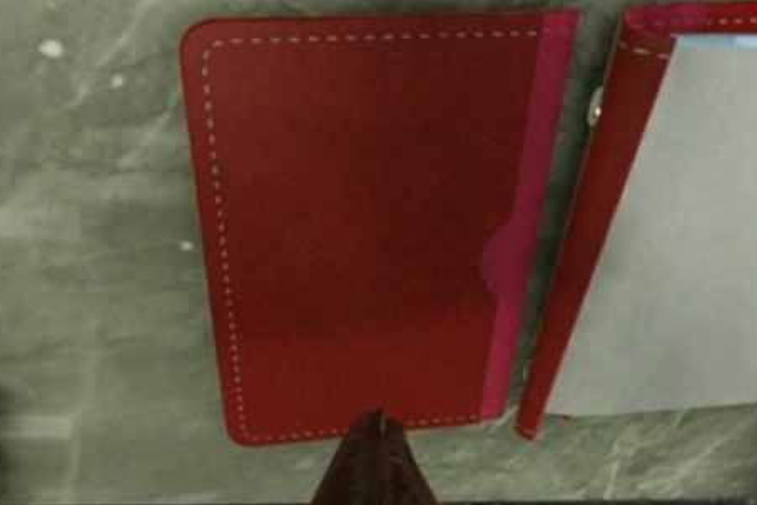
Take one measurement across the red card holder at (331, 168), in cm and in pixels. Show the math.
True span ~ 6.9 cm
Opposite edges: (200, 233), (539, 225)
Span in the image = sqrt((539 - 200)**2 + (233 - 225)**2) = 339 px
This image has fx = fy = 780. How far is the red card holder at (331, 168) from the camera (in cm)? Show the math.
Distance = focal length * true span / span in the image = 780 * 6.9 / 339 = 15.9 cm
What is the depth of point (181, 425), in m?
0.18
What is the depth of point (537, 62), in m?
0.14
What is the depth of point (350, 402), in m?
0.18
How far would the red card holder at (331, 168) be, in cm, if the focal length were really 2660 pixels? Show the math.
Distance = focal length * true span / span in the image = 2660 * 6.9 / 339 = 54.1 cm
